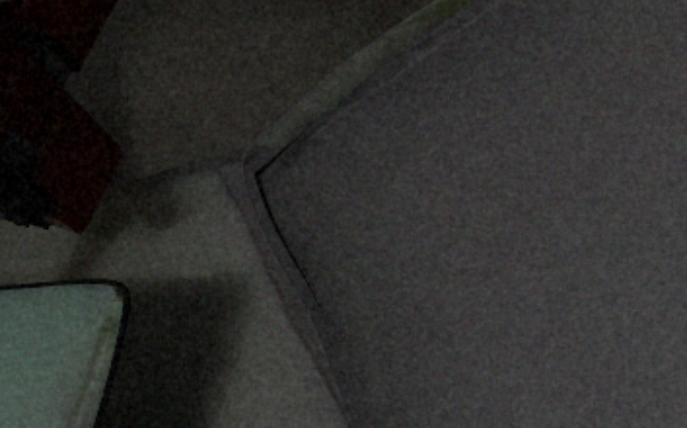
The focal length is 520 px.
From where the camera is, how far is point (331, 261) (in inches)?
12.27

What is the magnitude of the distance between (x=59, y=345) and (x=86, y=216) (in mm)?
160

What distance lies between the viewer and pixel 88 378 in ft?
0.803

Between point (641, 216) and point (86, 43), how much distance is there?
13.26 inches

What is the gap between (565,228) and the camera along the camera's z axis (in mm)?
215

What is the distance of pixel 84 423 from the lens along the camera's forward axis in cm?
23.9

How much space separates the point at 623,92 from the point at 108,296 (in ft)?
0.847

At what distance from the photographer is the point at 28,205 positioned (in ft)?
0.975

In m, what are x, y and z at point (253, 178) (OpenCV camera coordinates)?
(-0.073, -0.023, 0.426)

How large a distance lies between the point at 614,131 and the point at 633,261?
0.185 feet

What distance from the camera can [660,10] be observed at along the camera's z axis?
0.766 ft

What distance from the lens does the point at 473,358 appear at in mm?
220

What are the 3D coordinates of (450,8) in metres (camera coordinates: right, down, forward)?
(0.071, -0.132, 0.378)

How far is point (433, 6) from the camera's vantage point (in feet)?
1.276

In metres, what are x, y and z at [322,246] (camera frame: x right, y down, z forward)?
(-0.014, 0.024, 0.322)

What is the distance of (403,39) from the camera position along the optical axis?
0.392 meters
